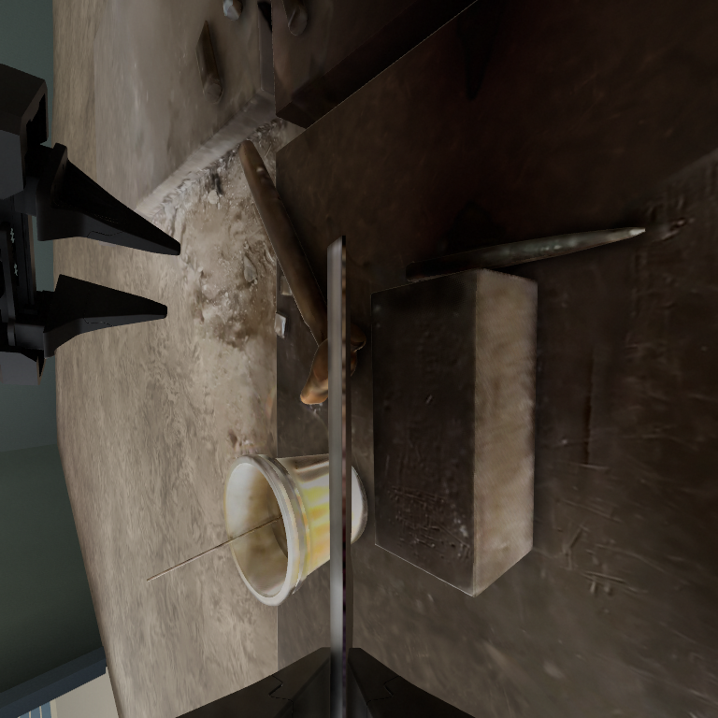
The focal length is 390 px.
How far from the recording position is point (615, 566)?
0.194m

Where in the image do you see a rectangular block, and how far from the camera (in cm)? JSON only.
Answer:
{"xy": [436, 455], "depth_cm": 19.4}

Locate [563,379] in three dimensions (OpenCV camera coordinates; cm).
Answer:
(11.0, 1.1, 20.8)

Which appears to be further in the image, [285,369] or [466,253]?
[285,369]

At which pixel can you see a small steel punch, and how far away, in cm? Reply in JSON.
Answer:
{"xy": [518, 254], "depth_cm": 21.3}

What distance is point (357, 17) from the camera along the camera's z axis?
313 millimetres

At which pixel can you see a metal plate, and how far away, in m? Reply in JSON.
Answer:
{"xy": [340, 491], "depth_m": 0.087}

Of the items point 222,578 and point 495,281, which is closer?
point 495,281

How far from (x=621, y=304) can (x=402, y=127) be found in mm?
197

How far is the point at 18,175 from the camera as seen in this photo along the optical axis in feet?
0.578

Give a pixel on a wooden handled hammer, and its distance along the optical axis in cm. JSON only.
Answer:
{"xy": [279, 230], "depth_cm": 37.3}

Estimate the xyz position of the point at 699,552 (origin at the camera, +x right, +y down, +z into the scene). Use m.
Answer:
(0.150, 0.085, 0.169)

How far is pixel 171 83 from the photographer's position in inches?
24.45

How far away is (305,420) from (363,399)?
0.092 m

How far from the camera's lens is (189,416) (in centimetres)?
76.4

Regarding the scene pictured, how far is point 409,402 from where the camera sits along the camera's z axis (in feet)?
0.672

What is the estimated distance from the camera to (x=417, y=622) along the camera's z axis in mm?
292

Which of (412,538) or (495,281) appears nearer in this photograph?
(495,281)

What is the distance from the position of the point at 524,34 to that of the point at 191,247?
63.2cm

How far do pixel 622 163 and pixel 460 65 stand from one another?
12.7 centimetres

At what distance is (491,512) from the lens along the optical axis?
0.189m
